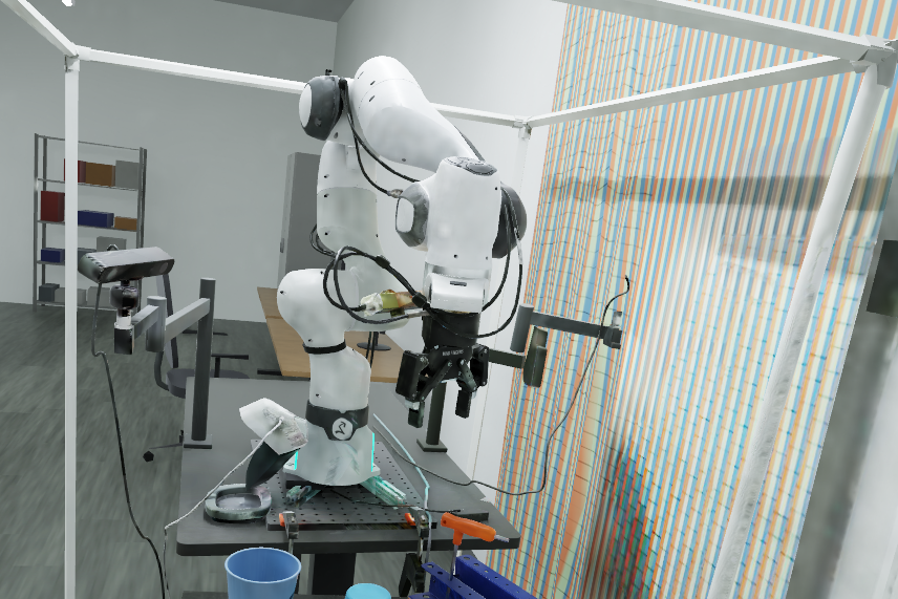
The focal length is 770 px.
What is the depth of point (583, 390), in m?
2.293
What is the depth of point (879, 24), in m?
1.320
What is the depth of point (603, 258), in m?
2.221
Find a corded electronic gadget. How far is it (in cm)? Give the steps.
Position in the image: (264, 455)
Edge pixels: (237, 523), (280, 406)
Size in pixels = sqrt((280 - 237)**2 + (523 - 406)**2) = 125 px
Actual size ~ 21.4 cm
Depth = focal length * actual size / size in pixels = 770 * 21.4 / 125 = 131.8 cm
